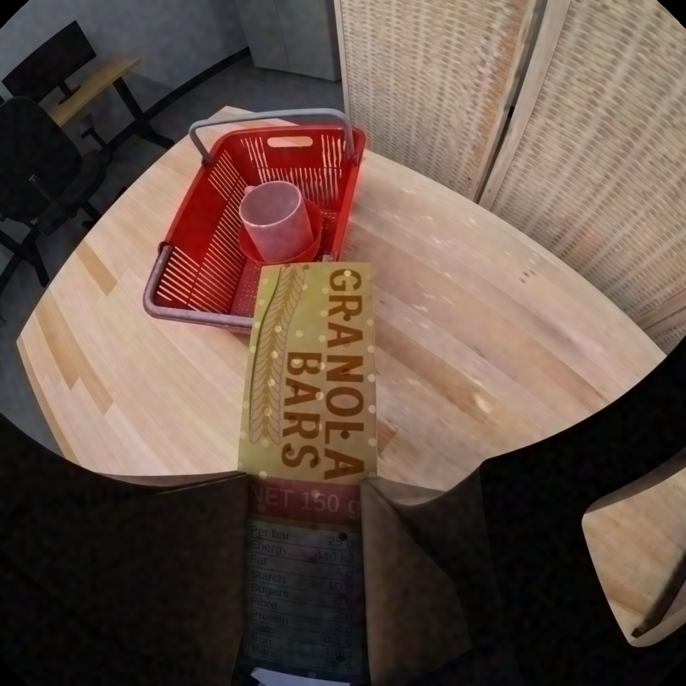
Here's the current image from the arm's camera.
Report the depth value at the red basket at <184, 235>. [centimetres] Just the number.

32.7

Point <481, 588> vs the pink cup at <273, 201>, which is nearer the lens?

point <481, 588>

Is the gap between the camera and point <236, 523> smaller than 12 centimeters? Yes or no?

Yes.

Is point <302, 501> more distant from the camera than 3.1 centimeters? Yes or no?

Yes.

Camera-wise, point <67, 196> or point <309, 490>, which is closer?

point <309, 490>

Next, the distance between the pink cup at <273, 201> and the red basket at <184, 235>. [centimetres] Just the number.

12.7

If I'm looking through this camera, how far away is point <354, 487>? [centimetres] Just the number.

7.0

